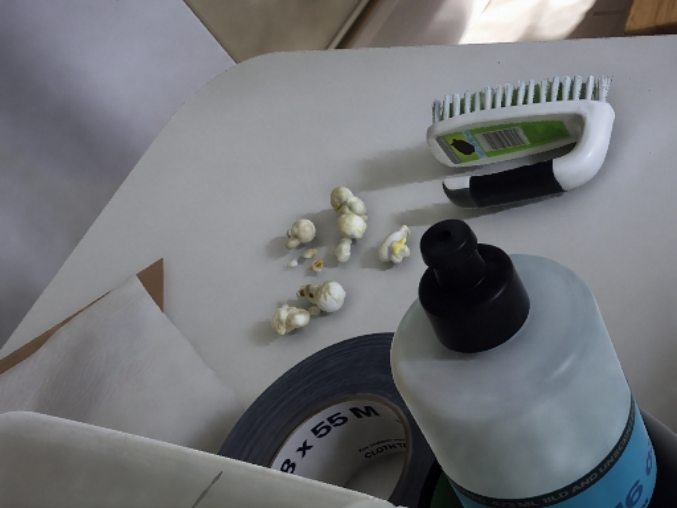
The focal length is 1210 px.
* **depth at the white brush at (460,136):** 67.7 cm
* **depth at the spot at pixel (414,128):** 76.1 cm
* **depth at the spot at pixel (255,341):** 71.4 cm
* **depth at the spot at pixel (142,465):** 18.8 cm
